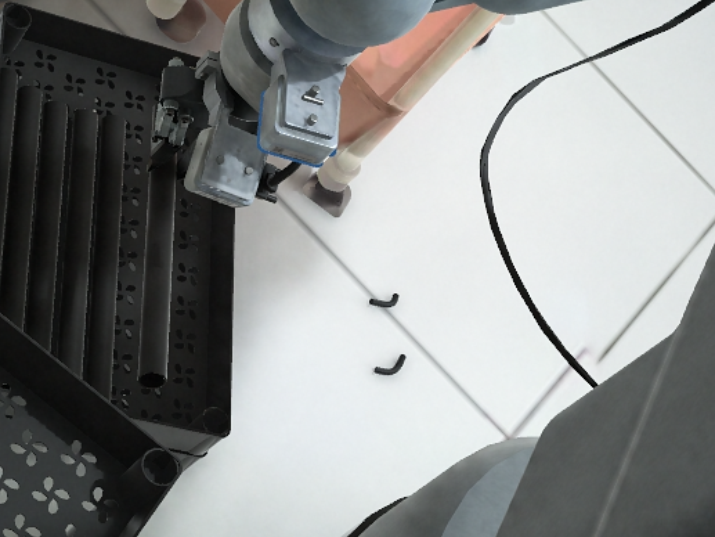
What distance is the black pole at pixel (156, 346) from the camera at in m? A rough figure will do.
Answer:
1.2 metres from the camera.
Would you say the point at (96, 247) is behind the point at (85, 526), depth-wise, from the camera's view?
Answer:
yep
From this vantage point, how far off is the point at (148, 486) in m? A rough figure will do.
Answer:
The depth is 1.0 metres.
